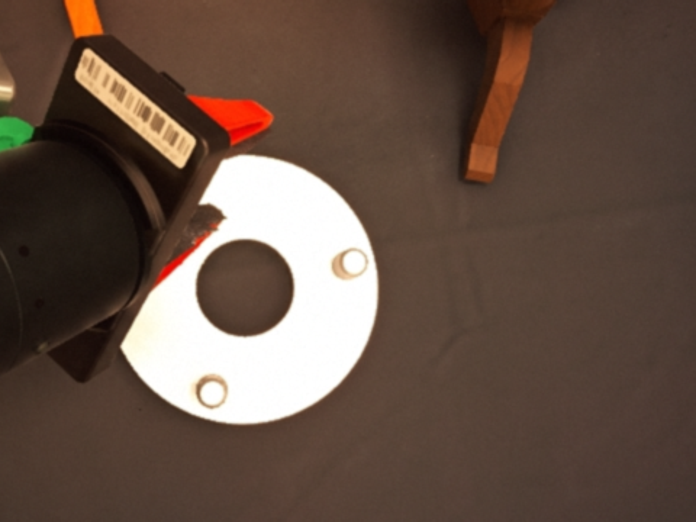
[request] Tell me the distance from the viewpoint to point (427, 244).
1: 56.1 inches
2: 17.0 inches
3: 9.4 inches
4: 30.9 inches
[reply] 2
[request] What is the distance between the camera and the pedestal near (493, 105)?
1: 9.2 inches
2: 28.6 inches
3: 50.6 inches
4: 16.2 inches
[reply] 4
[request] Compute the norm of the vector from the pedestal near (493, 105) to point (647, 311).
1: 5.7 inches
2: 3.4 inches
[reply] 1
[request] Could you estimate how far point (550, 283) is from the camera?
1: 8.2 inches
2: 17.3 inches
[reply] 2
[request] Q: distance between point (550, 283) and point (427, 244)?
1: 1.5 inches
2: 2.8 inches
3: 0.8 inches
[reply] 2
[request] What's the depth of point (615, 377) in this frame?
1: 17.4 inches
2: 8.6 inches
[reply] 1
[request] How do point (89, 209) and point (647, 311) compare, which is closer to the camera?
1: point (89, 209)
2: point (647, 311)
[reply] 1
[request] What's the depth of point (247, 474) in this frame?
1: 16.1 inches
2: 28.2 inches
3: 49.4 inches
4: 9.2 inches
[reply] 1
